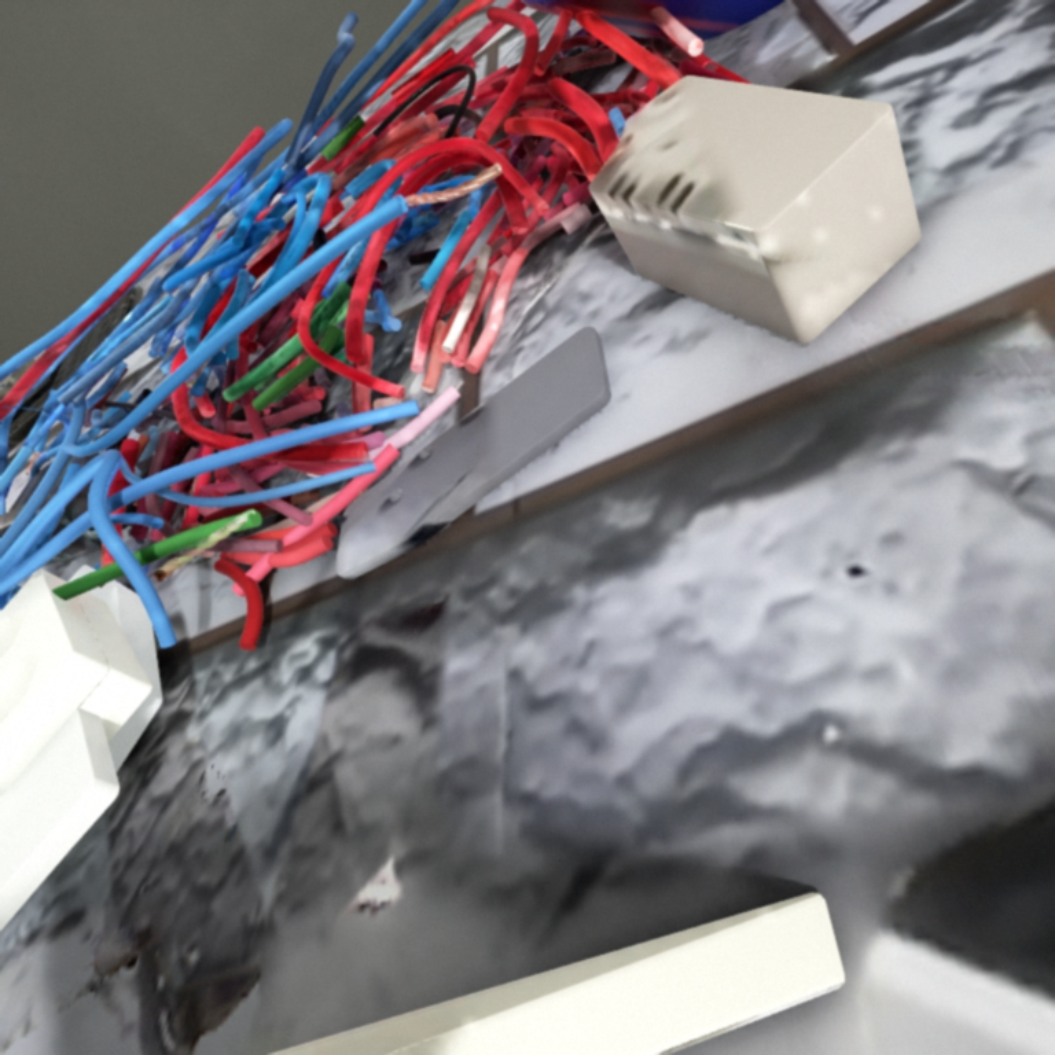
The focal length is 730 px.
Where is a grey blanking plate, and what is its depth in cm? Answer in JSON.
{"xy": [519, 427], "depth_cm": 14.4}
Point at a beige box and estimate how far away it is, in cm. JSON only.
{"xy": [750, 168], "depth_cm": 11.3}
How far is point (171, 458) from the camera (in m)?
0.23
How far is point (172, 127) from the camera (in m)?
1.19
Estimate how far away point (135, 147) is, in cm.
121.5
